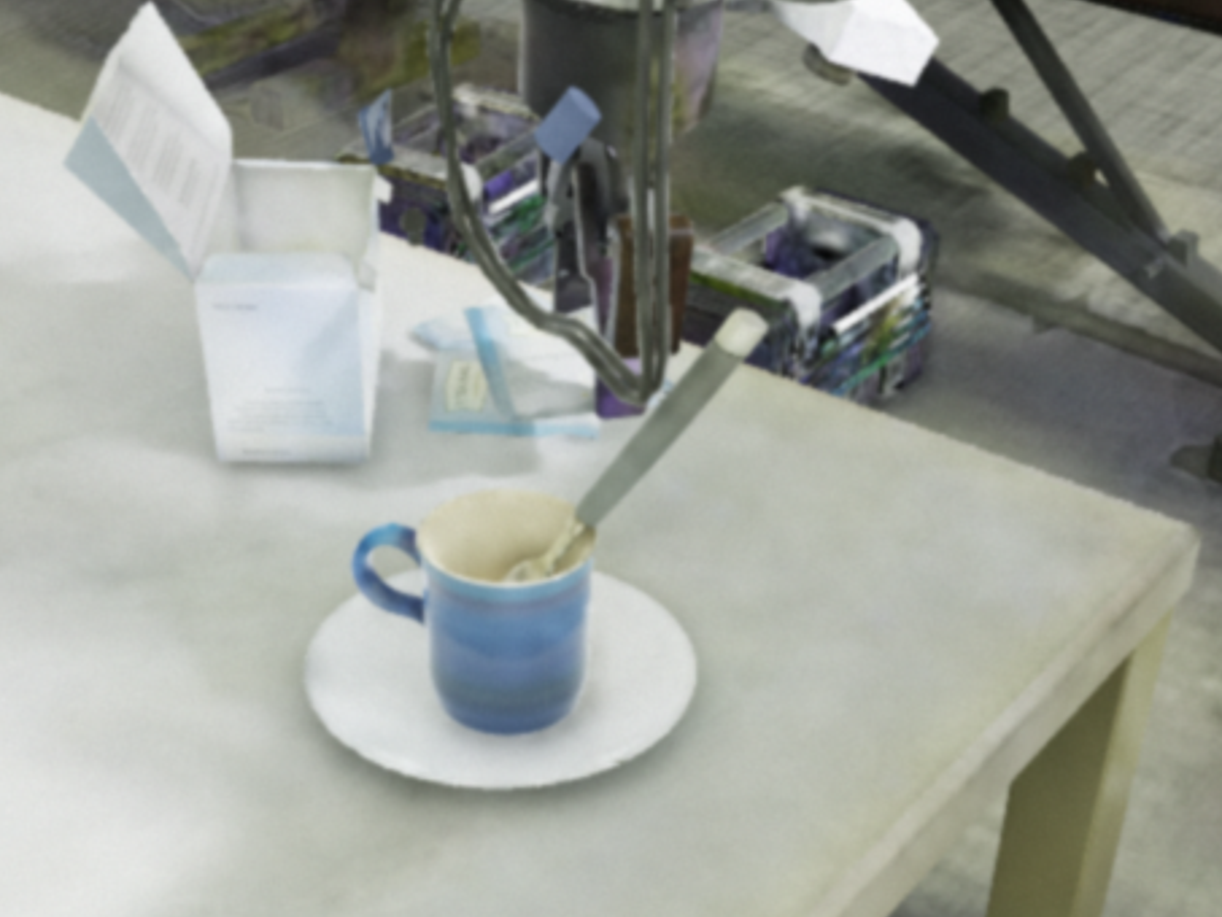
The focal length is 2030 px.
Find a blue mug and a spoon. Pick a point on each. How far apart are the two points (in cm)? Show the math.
Blue mug: at (473, 540), depth ~ 71.8 cm
Spoon: at (735, 351), depth ~ 66.6 cm
Difference in the image plane ~ 10.8 cm
Depth difference = 71.8 - 66.6 = 5.2 cm
Straight-line distance = sqrt(difference in the image plane**2 + depth difference**2) = sqrt(10.8**2 + 5.2**2) = 12.0 cm
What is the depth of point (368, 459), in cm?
87.2
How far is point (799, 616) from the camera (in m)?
0.794
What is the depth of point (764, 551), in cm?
83.0
